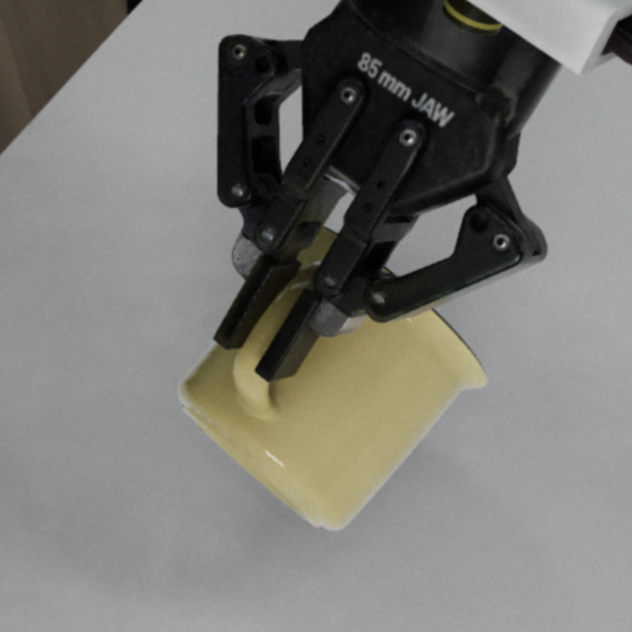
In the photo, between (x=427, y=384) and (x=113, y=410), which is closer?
(x=427, y=384)

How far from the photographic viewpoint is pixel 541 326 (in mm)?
799

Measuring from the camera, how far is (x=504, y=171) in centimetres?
56.3

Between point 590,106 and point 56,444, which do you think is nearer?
point 56,444

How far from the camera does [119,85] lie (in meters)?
0.882

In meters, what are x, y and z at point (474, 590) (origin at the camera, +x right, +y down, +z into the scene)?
(0.066, 0.114, 0.712)

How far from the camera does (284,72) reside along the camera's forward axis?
0.584 meters

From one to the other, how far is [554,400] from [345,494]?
16.6 cm

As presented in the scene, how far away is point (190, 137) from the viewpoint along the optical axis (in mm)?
862

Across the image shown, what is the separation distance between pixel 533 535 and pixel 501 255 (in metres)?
0.216

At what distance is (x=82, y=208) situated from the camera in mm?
829

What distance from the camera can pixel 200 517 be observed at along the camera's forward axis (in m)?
0.726

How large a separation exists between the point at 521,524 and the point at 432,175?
226 millimetres

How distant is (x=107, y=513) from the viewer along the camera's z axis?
72.5cm

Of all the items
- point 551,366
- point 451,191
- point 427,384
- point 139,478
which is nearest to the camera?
point 451,191

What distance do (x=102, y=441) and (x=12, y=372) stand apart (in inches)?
2.20

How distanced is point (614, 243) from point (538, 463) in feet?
0.451

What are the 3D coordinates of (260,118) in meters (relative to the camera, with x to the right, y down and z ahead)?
(-0.020, -0.070, 0.604)

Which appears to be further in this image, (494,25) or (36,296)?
(36,296)

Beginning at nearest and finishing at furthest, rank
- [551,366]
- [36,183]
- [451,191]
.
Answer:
1. [451,191]
2. [551,366]
3. [36,183]

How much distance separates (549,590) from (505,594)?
1.9cm

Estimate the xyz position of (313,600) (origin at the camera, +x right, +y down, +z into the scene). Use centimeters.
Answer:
(-0.1, 11.8, 70.5)

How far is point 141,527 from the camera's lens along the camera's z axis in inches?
28.41
